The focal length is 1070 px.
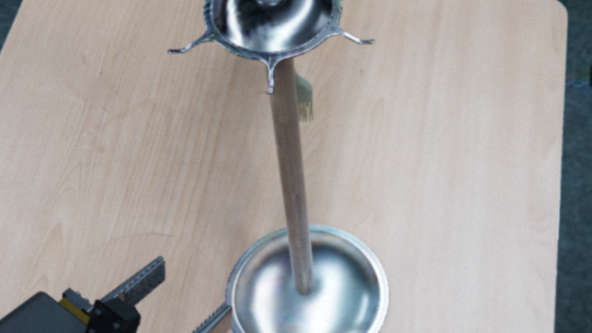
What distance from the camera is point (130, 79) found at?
112.4 centimetres

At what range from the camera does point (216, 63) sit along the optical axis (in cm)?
112.9

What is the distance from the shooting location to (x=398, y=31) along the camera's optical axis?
1.136 m

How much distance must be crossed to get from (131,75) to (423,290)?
38.9 centimetres

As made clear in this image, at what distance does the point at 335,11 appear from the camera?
64.1 cm

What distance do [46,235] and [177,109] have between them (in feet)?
0.608

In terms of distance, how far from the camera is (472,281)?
965 millimetres

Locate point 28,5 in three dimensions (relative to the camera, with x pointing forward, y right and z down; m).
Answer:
(1.195, -0.297, -0.179)

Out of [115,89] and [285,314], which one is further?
[115,89]

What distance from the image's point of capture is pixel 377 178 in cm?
103.4

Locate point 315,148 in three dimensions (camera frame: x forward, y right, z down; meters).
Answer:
(1.059, 0.020, -0.018)

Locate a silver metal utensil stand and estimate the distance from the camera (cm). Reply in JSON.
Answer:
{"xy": [330, 282], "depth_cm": 95.3}

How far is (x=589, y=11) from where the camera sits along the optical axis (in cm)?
192.3

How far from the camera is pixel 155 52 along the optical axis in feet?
3.749

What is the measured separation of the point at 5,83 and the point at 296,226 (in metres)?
0.440

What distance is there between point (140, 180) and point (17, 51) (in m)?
0.227

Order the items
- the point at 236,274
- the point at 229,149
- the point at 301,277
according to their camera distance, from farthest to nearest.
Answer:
the point at 229,149 → the point at 236,274 → the point at 301,277

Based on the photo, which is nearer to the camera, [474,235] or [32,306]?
[32,306]
